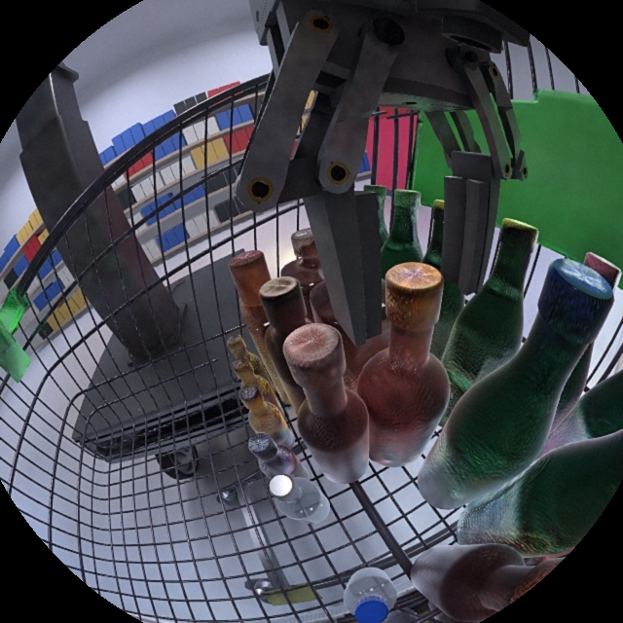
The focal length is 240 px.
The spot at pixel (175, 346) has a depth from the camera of 0.486 m.
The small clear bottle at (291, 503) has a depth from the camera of 0.123 m.
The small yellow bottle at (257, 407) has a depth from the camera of 0.180 m.
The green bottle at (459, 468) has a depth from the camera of 0.096 m.
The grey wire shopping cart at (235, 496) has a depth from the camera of 0.450 m.
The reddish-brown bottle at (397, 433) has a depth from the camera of 0.142 m.
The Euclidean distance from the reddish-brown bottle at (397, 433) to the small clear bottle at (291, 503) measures 0.085 m.
